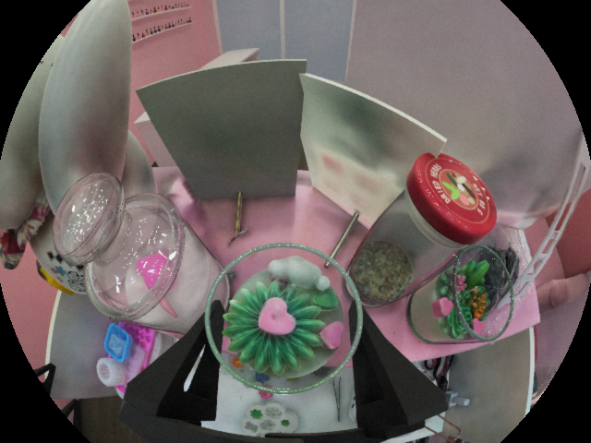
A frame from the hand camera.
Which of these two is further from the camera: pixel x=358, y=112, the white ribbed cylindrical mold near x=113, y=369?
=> Comparing the white ribbed cylindrical mold near x=113, y=369 and pixel x=358, y=112, the more distant object is the white ribbed cylindrical mold near x=113, y=369.
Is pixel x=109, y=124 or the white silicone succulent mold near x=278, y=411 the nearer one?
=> Looking at pixel x=109, y=124 and the white silicone succulent mold near x=278, y=411, what sits nearer the lens is pixel x=109, y=124.
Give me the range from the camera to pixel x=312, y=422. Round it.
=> Measured from the camera, pixel x=312, y=422 is 30 centimetres away.
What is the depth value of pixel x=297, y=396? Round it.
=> Pixel x=297, y=396 is at a depth of 34 centimetres.
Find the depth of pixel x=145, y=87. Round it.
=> Pixel x=145, y=87 has a depth from the camera of 11 centimetres.
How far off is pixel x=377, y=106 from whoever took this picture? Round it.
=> The image puts pixel x=377, y=106 at a depth of 10 centimetres.
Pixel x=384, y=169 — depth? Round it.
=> By my estimate, pixel x=384, y=169 is 14 centimetres from the camera.
